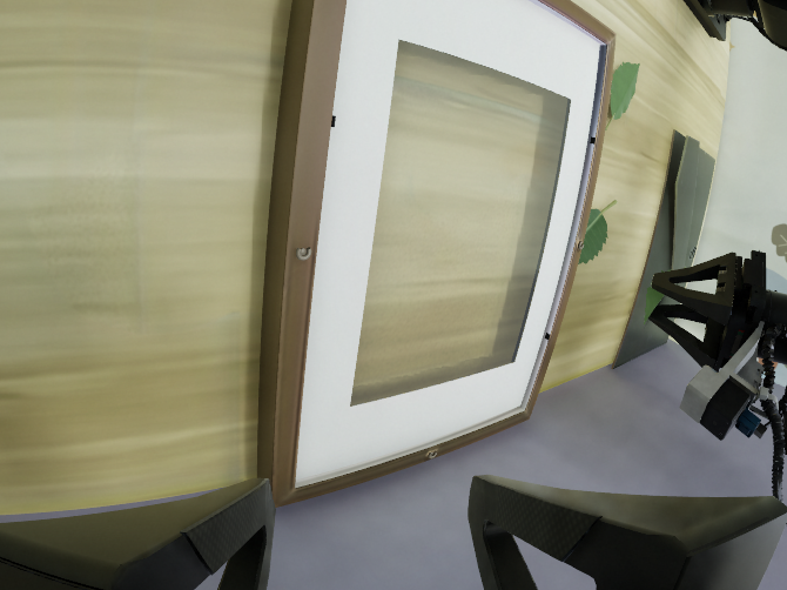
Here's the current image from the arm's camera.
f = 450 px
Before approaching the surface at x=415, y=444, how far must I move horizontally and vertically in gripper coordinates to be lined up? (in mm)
42 right / 72 down

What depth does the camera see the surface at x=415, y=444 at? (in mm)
298

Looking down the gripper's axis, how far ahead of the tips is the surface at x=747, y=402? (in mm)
107

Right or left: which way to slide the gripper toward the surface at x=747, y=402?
right

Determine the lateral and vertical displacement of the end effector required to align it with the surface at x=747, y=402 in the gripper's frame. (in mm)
271 right / 36 down

